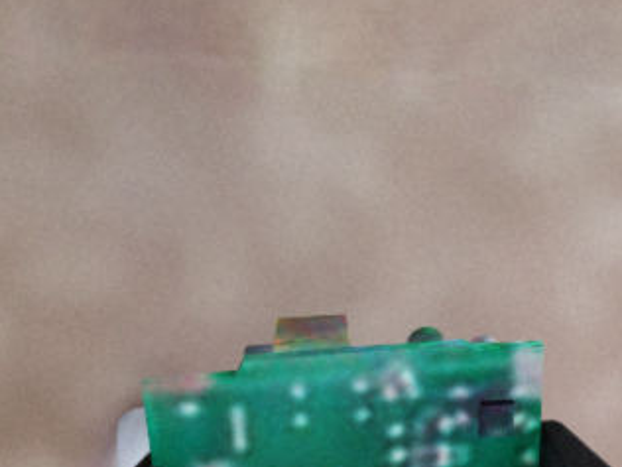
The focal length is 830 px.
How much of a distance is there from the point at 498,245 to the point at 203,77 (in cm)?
5.6

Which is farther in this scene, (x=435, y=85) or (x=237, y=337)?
(x=237, y=337)

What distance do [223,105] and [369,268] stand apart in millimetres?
38

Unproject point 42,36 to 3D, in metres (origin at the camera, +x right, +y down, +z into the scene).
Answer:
(-0.040, -0.030, 0.127)

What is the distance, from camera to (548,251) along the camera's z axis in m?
0.14

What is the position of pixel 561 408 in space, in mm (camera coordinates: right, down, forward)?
(48, 33, 157)

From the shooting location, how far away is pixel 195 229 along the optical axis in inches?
5.60

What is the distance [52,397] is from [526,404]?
0.322 ft

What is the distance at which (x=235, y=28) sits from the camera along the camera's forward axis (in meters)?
0.12

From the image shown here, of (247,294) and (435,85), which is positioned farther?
(247,294)

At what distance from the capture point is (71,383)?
0.16 metres

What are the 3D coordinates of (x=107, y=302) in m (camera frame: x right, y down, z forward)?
(-0.036, 0.012, 0.151)

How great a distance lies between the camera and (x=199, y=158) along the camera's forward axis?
13.5 centimetres

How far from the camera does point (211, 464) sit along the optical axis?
10.4cm

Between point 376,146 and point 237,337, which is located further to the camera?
point 237,337

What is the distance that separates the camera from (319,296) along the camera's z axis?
0.484ft

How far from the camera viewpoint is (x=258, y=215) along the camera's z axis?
14.0 centimetres

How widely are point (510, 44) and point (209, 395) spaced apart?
67 millimetres

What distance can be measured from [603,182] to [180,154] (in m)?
0.07

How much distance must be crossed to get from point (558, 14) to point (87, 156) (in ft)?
0.25

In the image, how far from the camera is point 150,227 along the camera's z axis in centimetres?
14.3
